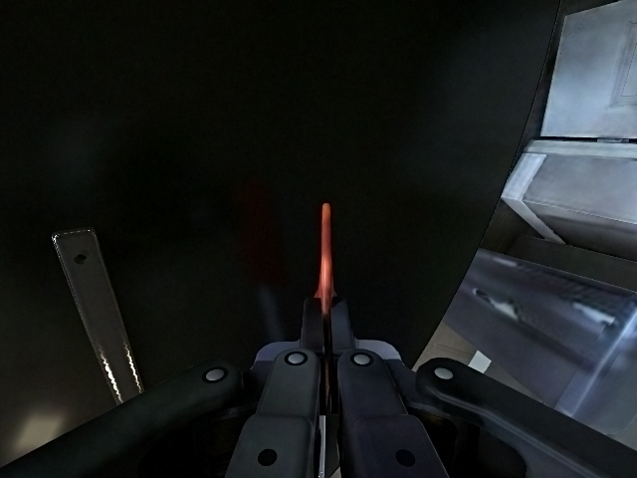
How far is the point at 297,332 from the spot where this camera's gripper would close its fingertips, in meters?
0.10

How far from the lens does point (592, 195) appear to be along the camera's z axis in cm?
114.8

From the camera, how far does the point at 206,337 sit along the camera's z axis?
0.19m

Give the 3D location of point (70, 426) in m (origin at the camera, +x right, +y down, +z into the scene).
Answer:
(-0.135, 0.102, 0.170)

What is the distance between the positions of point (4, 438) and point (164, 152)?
0.545 ft

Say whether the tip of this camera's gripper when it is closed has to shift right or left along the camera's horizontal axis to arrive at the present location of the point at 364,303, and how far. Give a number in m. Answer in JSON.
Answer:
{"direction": "right", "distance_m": 0.032}

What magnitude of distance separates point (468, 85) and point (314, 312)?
198mm

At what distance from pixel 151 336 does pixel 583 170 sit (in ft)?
5.09

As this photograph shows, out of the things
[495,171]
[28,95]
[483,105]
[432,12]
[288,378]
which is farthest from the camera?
[495,171]

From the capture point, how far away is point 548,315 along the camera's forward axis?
92.4 centimetres

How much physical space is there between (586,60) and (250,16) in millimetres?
1587

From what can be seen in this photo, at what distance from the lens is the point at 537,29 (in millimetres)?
224

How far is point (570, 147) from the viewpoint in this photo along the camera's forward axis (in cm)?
125.6

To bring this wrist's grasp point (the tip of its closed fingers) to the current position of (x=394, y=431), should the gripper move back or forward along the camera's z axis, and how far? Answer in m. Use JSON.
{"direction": "back", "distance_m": 0.071}

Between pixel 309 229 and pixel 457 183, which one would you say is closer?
pixel 309 229

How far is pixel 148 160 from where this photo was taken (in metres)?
0.15

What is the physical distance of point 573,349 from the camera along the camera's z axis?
847 millimetres

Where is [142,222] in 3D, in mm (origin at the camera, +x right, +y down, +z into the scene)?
(-87, -8, 154)

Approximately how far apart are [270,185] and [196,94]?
5.7 centimetres

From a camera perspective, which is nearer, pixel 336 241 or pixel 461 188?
pixel 336 241

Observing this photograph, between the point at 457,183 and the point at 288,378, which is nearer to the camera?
the point at 288,378

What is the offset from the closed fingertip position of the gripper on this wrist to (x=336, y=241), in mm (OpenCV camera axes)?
(10, -30, 84)

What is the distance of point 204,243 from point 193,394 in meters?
0.12

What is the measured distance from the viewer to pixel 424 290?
0.854ft

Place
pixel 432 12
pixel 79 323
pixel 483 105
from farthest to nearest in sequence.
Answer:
pixel 483 105
pixel 432 12
pixel 79 323

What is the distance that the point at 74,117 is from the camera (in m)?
0.13

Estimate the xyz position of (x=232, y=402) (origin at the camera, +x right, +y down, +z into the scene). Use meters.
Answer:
(-0.019, 0.036, 0.068)
